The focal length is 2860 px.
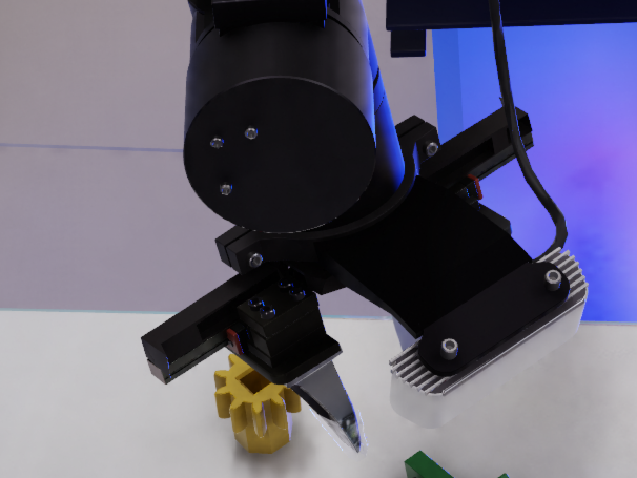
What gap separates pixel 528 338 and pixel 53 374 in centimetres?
27.3

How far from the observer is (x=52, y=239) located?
2.201m

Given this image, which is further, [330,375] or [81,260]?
[81,260]

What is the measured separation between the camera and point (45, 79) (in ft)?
7.597

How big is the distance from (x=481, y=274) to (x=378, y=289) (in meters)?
0.035

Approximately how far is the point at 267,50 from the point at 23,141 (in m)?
1.397

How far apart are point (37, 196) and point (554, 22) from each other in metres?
0.892

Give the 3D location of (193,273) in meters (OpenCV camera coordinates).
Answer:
(-0.094, 0.026, 2.167)

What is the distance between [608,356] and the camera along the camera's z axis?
1146 mm

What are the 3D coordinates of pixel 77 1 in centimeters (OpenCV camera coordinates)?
(-20.0, -19.7, 237.2)

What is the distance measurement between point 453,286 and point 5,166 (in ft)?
4.362

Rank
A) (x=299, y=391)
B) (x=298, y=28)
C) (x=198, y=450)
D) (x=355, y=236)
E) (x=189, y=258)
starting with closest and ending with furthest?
(x=298, y=28)
(x=355, y=236)
(x=299, y=391)
(x=198, y=450)
(x=189, y=258)

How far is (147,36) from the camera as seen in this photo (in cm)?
233.9

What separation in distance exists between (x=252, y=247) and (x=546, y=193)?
10.7 cm

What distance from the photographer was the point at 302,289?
3.260 ft

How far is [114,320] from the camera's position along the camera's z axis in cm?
117.8

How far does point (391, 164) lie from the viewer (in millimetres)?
991

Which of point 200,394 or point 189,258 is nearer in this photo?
point 200,394

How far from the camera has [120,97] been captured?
7.532ft

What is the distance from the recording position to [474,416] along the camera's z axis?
113.2cm

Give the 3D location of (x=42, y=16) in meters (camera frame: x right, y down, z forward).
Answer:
(-0.228, -0.184, 2.364)

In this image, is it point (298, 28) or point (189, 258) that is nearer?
point (298, 28)

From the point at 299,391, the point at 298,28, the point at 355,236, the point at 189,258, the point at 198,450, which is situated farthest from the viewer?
the point at 189,258
